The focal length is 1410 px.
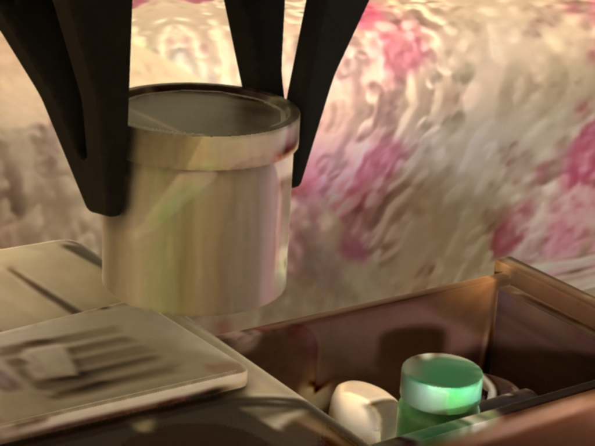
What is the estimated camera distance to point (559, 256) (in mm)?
1308

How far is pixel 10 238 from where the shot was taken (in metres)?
0.947

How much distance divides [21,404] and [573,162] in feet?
3.172

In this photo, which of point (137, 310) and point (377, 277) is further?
point (377, 277)

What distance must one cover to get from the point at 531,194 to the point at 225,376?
898 mm

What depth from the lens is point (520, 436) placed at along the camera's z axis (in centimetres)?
49.4

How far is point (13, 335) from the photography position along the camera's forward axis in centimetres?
41.2

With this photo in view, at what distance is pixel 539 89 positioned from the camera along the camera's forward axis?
4.028 ft

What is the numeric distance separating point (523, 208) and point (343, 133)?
234 mm

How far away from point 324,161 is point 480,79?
0.177 m

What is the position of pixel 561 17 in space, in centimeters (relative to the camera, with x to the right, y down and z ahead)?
(23.8, -18.6, 127.4)

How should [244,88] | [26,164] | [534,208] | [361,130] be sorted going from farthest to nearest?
1. [534,208]
2. [361,130]
3. [26,164]
4. [244,88]

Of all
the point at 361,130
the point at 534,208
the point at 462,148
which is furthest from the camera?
the point at 534,208

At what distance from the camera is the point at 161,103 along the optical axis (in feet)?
1.239

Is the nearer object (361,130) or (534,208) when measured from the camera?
(361,130)

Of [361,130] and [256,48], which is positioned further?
[361,130]

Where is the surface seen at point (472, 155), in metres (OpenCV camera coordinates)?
(0.149, -0.058, 1.200)

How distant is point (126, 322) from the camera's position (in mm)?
425

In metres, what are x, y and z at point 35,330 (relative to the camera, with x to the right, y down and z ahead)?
(-0.077, 0.032, 0.416)

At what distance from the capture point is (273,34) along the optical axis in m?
0.400

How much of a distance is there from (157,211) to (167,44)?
713mm

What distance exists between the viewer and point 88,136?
0.351 m

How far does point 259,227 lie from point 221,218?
0.47 inches
